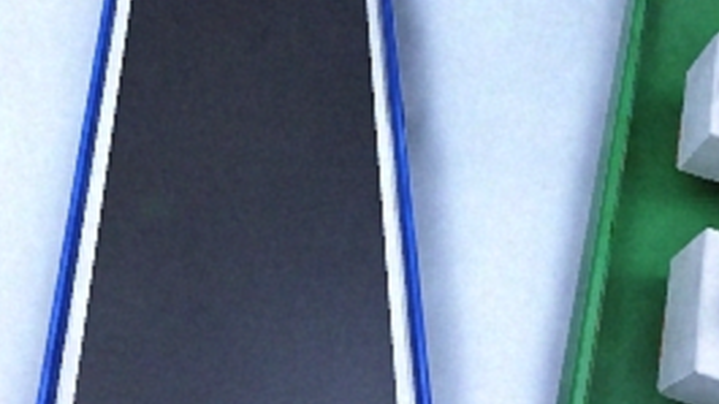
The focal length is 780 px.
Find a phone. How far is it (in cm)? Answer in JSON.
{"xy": [286, 139], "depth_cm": 15.2}
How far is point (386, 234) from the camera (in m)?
0.141
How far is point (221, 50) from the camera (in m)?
0.163
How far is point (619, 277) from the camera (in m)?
0.146
